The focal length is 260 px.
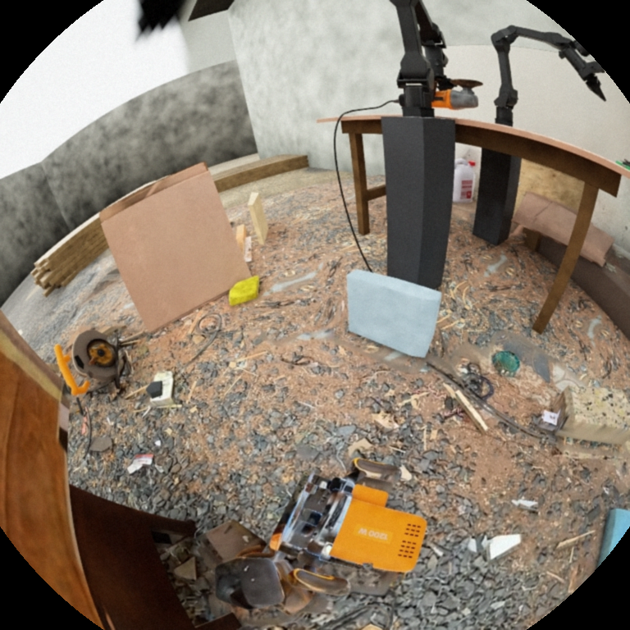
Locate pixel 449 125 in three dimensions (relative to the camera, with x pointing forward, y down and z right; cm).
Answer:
(47.4, -47.8, 34.0)

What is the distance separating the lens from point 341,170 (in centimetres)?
233.8

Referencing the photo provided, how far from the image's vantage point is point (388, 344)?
69.1cm

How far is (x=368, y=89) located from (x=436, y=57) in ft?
4.658

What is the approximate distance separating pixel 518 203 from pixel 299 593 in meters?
1.779

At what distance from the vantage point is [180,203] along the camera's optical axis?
84.6cm

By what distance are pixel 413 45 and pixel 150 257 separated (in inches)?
42.52

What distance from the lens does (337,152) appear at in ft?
7.308

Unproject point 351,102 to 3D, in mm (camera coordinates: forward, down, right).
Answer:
(1696, -1813, 311)

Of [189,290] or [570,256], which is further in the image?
[189,290]

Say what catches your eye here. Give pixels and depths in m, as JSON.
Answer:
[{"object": "pale grey-blue block", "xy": [387, 319], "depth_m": 0.643}, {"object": "grinder", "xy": [460, 100], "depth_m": 0.498}, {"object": "orange machine", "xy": [382, 533], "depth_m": 0.293}]

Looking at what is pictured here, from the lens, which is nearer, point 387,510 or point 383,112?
point 387,510

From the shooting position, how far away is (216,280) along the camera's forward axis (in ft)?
3.191

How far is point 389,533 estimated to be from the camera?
0.292m

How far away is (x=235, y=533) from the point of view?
1.099 feet

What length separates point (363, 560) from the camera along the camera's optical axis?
0.264m

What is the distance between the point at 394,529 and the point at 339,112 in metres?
2.694

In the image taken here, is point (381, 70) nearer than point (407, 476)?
No
